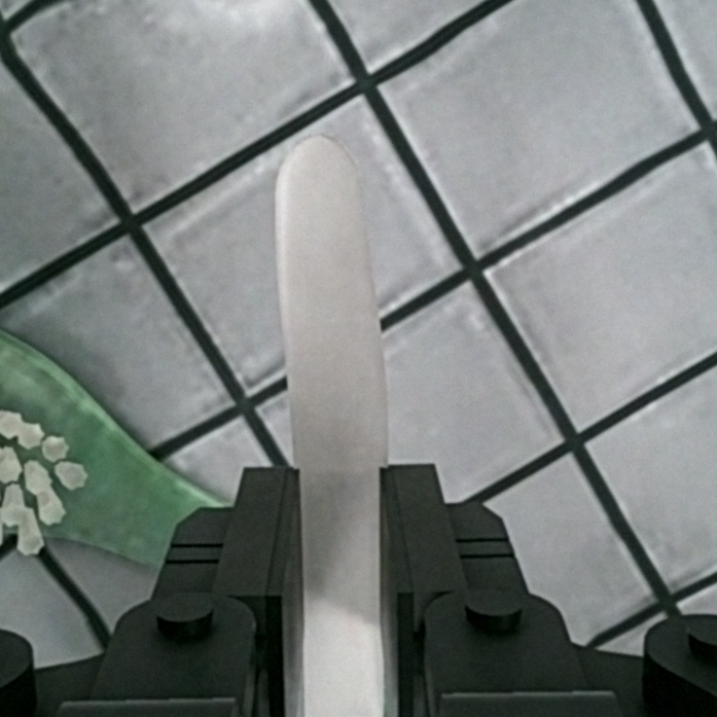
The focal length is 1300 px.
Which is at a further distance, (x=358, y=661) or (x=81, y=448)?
(x=81, y=448)

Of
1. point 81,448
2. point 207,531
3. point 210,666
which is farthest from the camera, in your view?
point 81,448

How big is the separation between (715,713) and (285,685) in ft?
0.14

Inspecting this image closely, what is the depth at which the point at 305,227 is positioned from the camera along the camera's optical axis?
141 millimetres

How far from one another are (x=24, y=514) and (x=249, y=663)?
0.409ft

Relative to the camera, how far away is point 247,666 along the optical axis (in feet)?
0.35

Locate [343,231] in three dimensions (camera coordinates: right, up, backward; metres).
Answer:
(-0.002, 0.014, -0.141)

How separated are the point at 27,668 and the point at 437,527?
46 millimetres

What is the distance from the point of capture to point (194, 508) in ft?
0.78

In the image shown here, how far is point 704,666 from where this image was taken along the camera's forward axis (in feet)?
0.34

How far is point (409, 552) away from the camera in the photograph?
129 millimetres

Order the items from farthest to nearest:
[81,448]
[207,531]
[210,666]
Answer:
[81,448]
[207,531]
[210,666]

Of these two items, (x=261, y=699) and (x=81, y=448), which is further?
(x=81, y=448)

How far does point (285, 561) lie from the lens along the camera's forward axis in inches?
5.02

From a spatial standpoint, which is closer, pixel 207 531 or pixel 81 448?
pixel 207 531

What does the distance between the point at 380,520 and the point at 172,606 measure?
0.04 m

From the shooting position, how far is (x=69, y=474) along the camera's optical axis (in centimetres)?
22.0

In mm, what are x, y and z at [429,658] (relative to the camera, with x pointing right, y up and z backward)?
(6, -24, -107)

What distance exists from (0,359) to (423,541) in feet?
0.39

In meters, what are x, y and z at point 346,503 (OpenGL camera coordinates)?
(-0.001, -0.017, -0.154)

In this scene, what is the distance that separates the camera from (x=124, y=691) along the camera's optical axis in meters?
0.10

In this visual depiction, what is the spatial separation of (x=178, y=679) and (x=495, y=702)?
0.090 feet

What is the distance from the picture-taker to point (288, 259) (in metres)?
0.14
